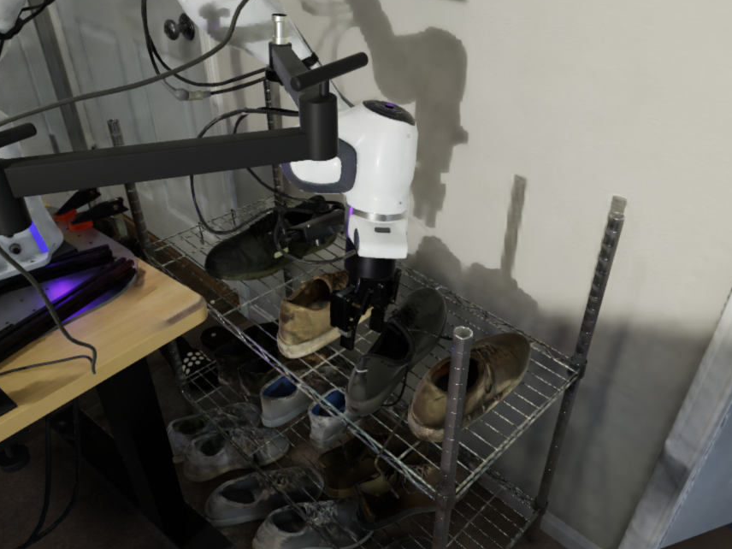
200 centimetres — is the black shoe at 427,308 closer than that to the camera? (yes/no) yes
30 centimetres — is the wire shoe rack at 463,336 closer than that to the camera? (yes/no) no
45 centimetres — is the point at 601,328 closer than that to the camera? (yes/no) no
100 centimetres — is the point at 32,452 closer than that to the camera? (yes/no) no
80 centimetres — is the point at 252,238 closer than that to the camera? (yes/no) no
